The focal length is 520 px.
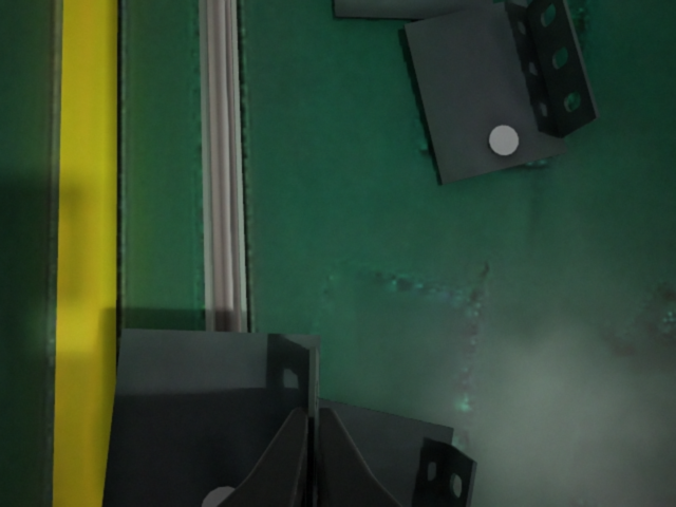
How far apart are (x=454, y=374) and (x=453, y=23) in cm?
13.0

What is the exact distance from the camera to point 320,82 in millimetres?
195

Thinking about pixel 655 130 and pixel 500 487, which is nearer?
pixel 500 487

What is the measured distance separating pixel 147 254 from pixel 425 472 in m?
0.121

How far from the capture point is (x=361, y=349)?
17.8 cm

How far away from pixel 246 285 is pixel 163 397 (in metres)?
0.061

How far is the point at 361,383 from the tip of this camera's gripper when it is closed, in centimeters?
6.4

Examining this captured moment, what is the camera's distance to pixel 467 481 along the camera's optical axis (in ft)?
0.496

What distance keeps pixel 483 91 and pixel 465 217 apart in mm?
48

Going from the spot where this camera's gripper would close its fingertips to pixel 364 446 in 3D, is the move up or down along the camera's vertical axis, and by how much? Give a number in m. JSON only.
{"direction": "down", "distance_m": 0.024}

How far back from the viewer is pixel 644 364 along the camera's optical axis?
18.1cm

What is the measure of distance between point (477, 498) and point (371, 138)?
130mm

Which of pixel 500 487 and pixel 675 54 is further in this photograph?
pixel 675 54

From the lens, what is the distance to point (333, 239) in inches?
7.27

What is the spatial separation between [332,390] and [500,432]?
59 mm

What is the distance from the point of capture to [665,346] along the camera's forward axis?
0.183 metres

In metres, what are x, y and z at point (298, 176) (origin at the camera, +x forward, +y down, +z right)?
(0.188, -0.028, -0.014)

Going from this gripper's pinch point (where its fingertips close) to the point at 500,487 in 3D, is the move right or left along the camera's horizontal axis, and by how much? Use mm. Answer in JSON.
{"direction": "right", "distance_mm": 59}

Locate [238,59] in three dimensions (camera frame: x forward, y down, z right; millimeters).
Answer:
(195, -73, -38)

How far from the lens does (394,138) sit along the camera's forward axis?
0.192 meters

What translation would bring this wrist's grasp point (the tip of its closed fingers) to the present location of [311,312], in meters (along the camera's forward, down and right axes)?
(0.066, -0.019, -0.004)

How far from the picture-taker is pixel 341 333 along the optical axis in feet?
0.587

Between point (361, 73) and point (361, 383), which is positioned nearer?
point (361, 383)

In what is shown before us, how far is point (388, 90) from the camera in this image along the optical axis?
0.642 ft

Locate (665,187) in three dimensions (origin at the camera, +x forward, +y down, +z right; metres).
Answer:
(0.193, -0.025, 0.122)
